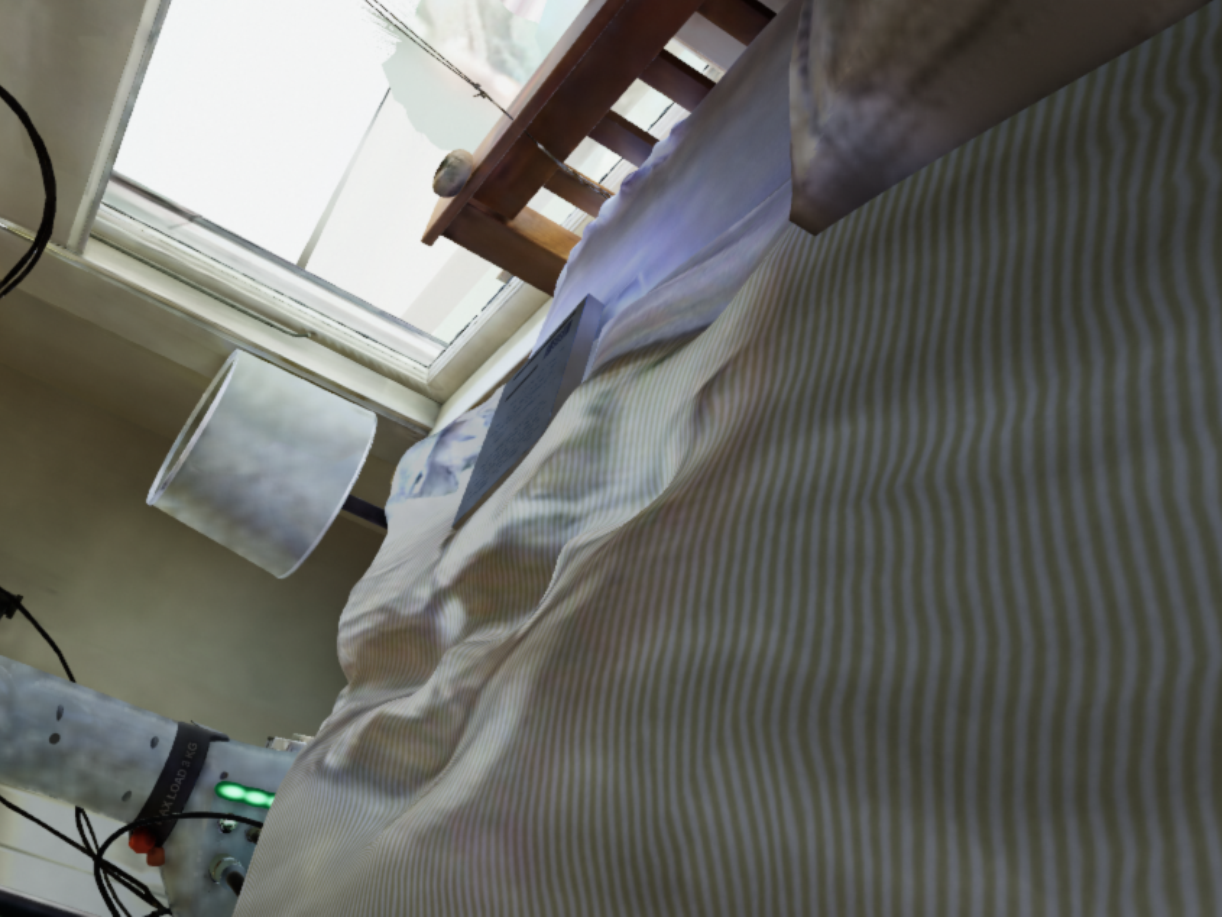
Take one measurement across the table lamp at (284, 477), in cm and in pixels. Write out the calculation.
Physical size ≈ 26.4 cm
Endpoints: (241, 555), (332, 393)
Size in pixels = √((332 - 241)² + (555 - 393)²) = 186 px
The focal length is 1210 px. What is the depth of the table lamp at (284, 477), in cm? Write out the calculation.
Distance = focal length × physical size / size in pixels = 1210 × 26.4 / 186 = 171.7 cm
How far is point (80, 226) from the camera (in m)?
1.66
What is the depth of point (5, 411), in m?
2.04
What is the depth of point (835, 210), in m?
0.58
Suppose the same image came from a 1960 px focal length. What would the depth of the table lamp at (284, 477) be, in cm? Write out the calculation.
Distance = focal length × physical size / size in pixels = 1960 × 26.4 / 186 = 278.2 cm
